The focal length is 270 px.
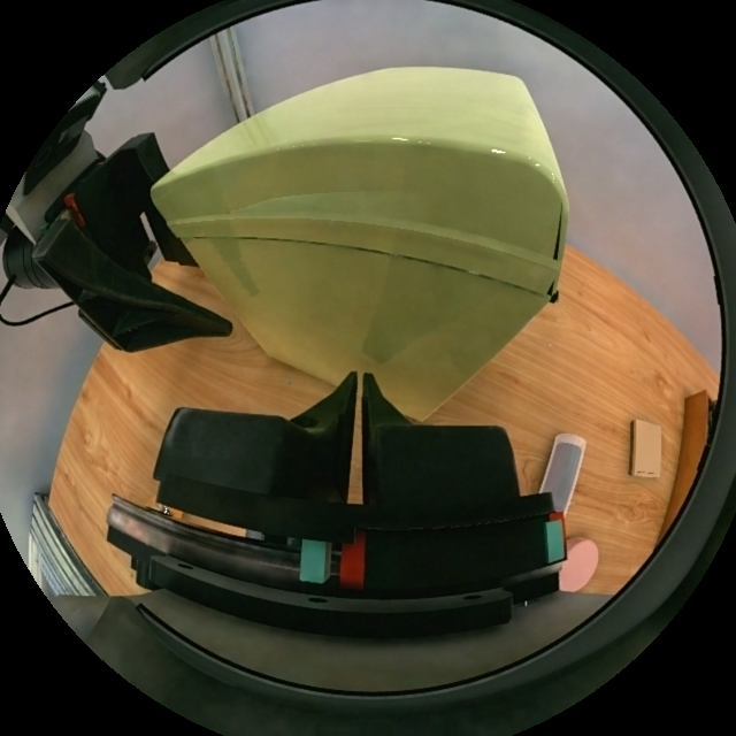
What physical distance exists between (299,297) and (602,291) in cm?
40.4

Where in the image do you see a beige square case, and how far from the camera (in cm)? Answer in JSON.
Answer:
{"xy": [641, 431], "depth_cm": 19.4}

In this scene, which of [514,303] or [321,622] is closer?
[321,622]

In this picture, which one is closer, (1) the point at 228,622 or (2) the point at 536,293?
(1) the point at 228,622

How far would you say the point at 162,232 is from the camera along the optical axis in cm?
12.9

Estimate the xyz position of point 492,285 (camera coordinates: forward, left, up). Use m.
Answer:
(0.060, -0.031, 0.020)

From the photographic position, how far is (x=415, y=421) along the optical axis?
0.218 metres

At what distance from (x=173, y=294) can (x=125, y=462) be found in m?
0.224

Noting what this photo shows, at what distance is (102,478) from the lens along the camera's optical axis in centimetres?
18.7

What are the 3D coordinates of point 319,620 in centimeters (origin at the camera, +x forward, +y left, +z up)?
(2.1, 0.5, -2.8)

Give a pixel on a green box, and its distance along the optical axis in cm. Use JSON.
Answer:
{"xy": [403, 237], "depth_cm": 5.9}

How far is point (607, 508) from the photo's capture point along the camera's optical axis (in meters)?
0.179

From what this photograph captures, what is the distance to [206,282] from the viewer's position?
0.892 ft

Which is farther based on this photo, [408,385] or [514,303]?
[408,385]

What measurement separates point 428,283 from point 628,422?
332 millimetres

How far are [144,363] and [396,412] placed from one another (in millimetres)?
300

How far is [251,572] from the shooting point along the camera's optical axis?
0.028 m

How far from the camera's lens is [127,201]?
0.302ft

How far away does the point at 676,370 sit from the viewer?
0.232 m
